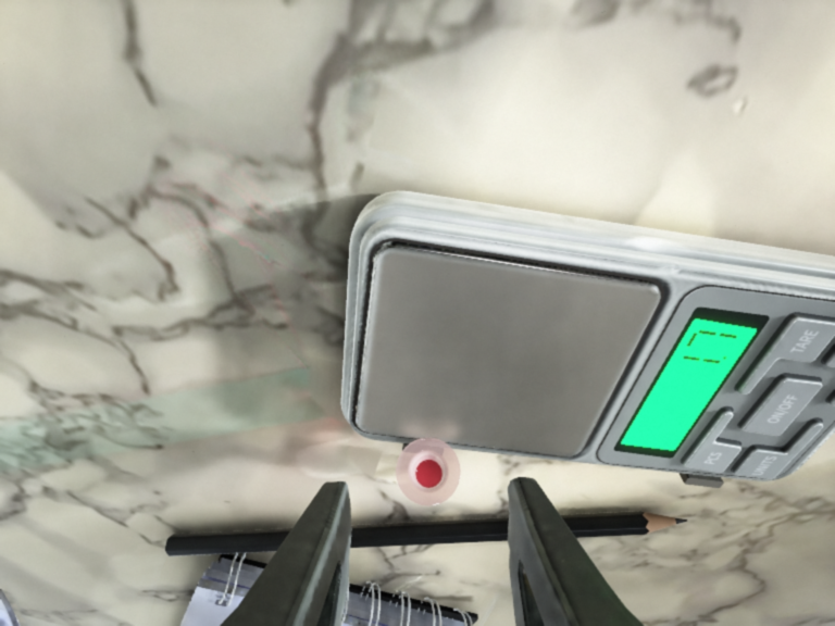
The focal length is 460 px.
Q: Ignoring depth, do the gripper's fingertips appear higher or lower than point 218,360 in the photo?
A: lower
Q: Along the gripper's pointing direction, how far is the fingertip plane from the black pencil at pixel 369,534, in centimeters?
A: 2.8 centimeters
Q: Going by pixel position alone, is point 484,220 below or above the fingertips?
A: above
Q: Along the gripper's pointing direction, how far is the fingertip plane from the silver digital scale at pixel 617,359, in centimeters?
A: 1.4 centimeters
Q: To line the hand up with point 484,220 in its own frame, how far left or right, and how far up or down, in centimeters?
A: right by 1.0 centimeters, up by 5.6 centimeters
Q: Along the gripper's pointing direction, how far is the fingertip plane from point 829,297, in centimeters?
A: 1.4 centimeters
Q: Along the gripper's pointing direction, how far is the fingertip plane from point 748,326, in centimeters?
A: 1.4 centimeters
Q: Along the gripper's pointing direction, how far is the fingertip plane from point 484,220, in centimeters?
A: 1.8 centimeters
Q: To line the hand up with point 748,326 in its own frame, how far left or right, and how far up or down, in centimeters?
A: right by 6.5 centimeters, up by 3.5 centimeters
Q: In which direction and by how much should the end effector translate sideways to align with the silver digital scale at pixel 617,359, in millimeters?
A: right by 40 millimeters
